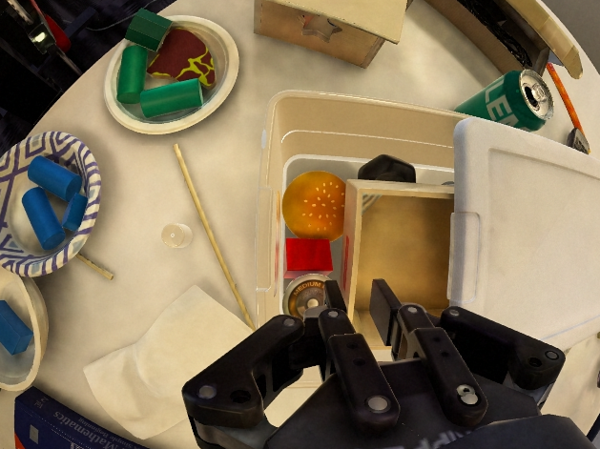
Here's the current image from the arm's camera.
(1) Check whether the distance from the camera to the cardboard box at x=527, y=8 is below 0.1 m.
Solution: no
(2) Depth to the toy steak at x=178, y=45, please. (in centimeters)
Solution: 28.0 cm
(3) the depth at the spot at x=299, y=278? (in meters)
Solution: 0.252 m
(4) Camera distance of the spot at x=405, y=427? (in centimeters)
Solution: 6.4 cm
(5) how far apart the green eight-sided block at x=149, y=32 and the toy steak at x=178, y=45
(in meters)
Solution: 0.038 m
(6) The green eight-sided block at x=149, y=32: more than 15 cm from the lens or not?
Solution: yes
